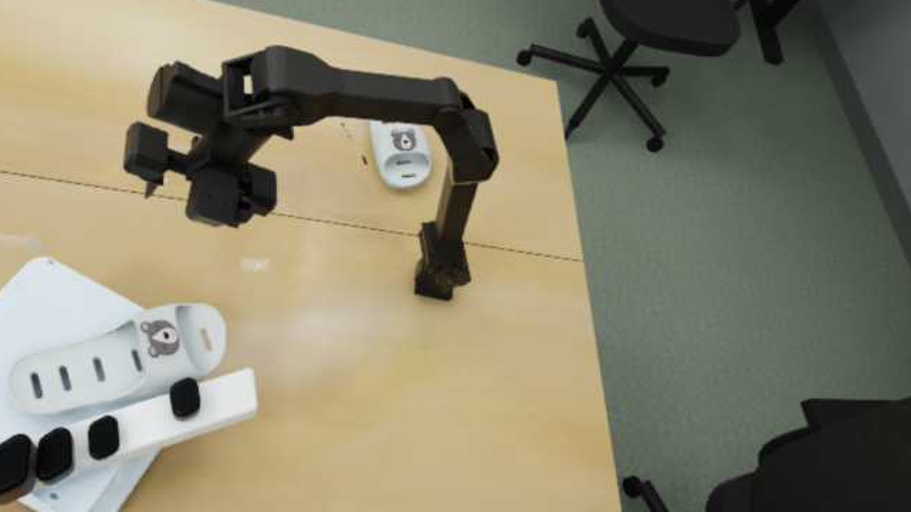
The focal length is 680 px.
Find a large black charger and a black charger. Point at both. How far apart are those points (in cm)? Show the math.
Large black charger: pixel (7, 464), depth ≈ 65.6 cm
Black charger: pixel (61, 463), depth ≈ 68.8 cm
Difference across the image ≈ 3.8 cm
Depth difference = 68.8 - 65.6 = 3.2 cm
Straight-line distance = √(difference across the image² + depth difference²) = √(3.8² + 3.2²) = 5.0 cm
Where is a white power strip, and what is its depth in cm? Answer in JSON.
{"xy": [230, 394], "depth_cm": 79.7}
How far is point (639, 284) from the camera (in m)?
2.231
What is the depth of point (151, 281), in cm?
103.9
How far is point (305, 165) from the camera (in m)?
1.216
